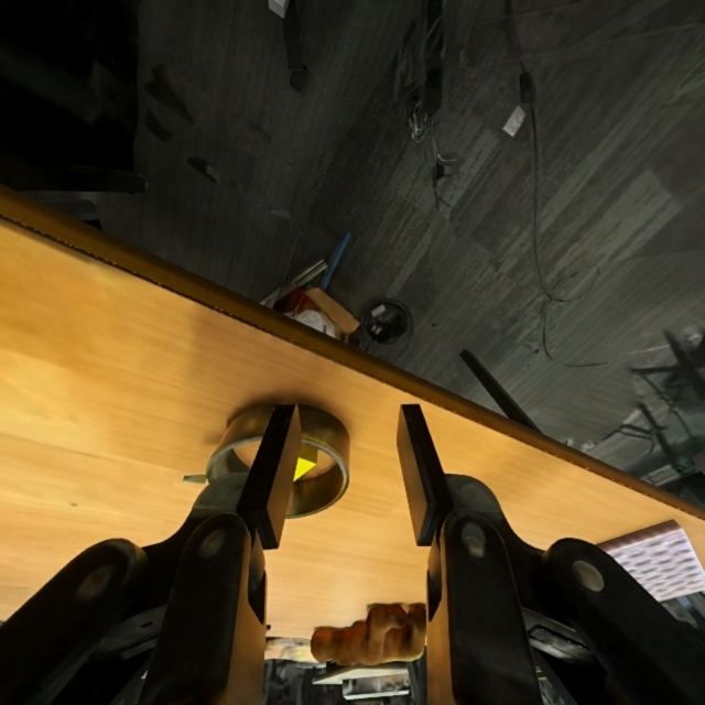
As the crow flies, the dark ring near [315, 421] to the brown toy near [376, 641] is 44 cm.
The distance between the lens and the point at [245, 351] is 13 cm.
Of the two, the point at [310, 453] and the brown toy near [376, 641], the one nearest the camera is the point at [310, 453].
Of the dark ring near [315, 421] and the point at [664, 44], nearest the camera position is the dark ring near [315, 421].
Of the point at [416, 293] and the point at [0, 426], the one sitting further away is the point at [416, 293].
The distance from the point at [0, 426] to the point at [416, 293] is 105 cm.
